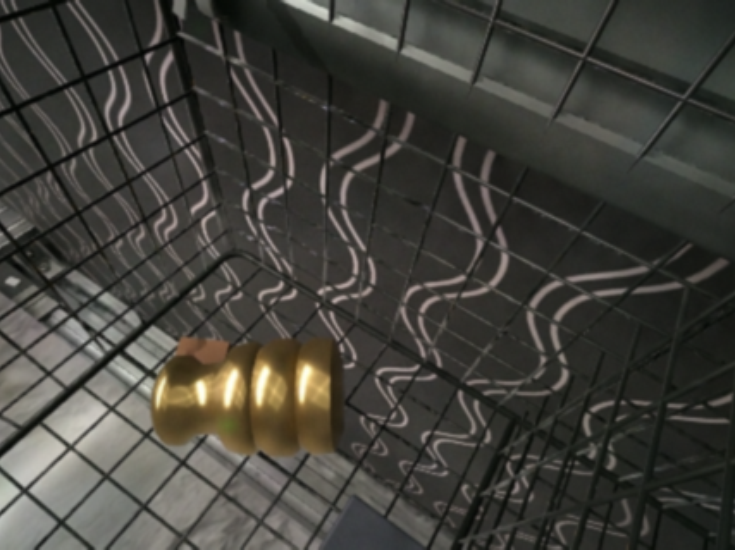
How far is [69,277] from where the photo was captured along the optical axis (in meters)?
0.501

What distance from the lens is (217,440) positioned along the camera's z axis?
15.69 inches

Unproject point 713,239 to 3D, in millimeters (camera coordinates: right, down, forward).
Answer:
(49, -5, 61)

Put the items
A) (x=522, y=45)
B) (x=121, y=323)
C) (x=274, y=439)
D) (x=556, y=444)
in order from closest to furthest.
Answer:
1. (x=522, y=45)
2. (x=274, y=439)
3. (x=556, y=444)
4. (x=121, y=323)

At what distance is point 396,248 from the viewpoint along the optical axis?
0.516 feet

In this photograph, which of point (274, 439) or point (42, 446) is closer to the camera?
point (274, 439)

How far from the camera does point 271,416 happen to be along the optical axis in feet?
0.316

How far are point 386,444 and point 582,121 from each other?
11.65 inches

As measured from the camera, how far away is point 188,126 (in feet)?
0.573

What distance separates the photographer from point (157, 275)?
343 mm

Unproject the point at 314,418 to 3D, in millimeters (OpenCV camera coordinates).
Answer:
(-12, 32, 97)

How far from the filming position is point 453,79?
0.066m

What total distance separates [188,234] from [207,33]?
137mm

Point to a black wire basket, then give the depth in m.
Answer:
(730,458), 0.039 m

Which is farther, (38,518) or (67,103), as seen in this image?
(38,518)

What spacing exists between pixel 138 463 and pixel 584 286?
377 millimetres

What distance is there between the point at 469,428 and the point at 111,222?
27.7cm

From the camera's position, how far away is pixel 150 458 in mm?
365
